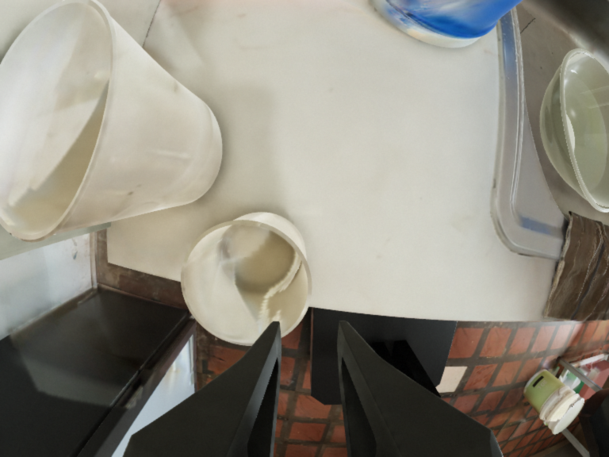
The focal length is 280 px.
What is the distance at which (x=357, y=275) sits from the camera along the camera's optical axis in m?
0.191

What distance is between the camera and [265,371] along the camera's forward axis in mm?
70

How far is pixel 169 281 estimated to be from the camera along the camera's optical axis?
1213 mm

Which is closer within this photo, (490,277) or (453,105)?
(453,105)

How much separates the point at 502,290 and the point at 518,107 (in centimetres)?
15.8

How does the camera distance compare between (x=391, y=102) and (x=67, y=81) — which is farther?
(x=391, y=102)

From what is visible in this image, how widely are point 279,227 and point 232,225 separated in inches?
2.04

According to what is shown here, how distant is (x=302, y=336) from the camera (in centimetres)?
126.0

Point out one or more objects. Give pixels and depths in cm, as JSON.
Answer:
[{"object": "stainless steel sink", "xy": [538, 216], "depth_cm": 18.8}, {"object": "off-white container", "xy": [70, 118], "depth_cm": 10.7}, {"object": "cup", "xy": [267, 262], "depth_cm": 18.6}]

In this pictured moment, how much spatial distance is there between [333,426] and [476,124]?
175.3 cm

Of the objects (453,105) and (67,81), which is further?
(453,105)

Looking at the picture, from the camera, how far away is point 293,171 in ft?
0.587

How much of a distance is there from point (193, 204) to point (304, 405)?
1.535 m

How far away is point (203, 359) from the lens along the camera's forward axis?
128.5 cm

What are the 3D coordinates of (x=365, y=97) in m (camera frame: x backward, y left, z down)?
(-0.171, -0.041, -0.089)

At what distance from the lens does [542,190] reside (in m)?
0.184

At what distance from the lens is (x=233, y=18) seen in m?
0.159

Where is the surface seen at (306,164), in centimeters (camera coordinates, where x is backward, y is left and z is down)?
(-17.8, -0.1, -4.2)
